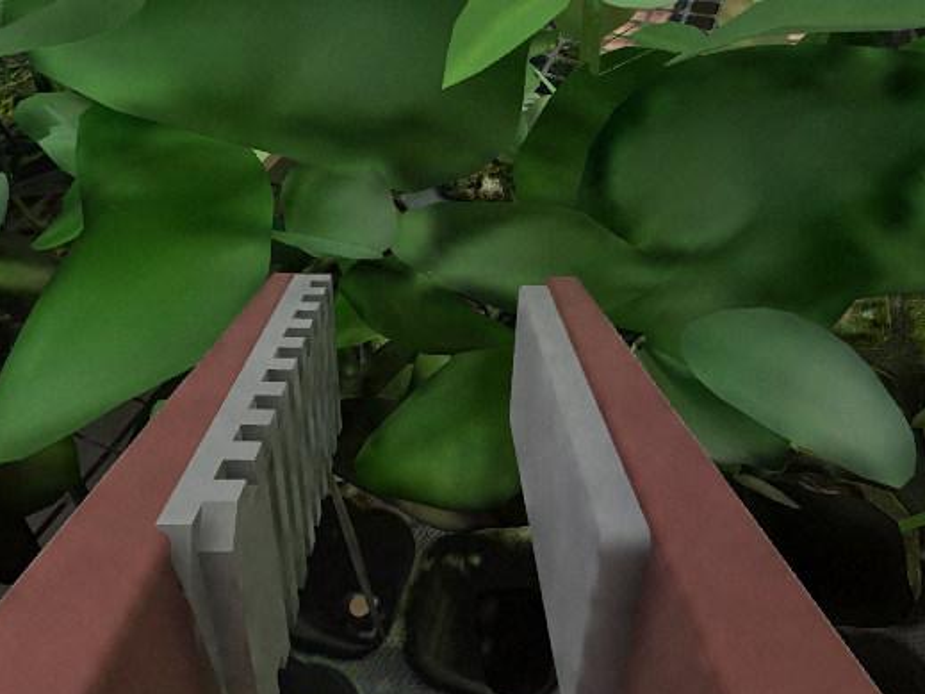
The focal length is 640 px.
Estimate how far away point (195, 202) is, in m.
0.088
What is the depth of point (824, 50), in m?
0.104
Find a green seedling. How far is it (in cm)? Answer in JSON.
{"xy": [733, 355], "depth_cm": 7.1}
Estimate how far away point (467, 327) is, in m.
0.093
